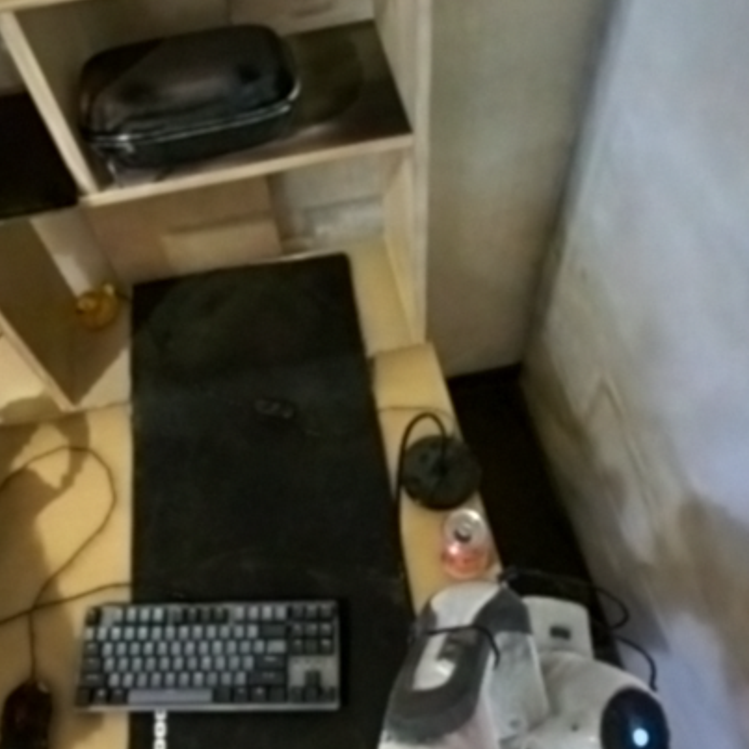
- check: width of the black case < 6 centimeters? Answer yes or no.
- no
- Please estimate how far the black computer mouse near (30, 731) lies from the black case near (138, 80).
- 83.8 centimeters
- Next: the black computer mouse near (30, 731) or the black case, which is closer to the camera?
- the black case
- The length of the black case is what?
- 25.3 centimeters
- What's the distance from my viewpoint to the black desk mat near (246, 486)?
- 121.8 centimeters
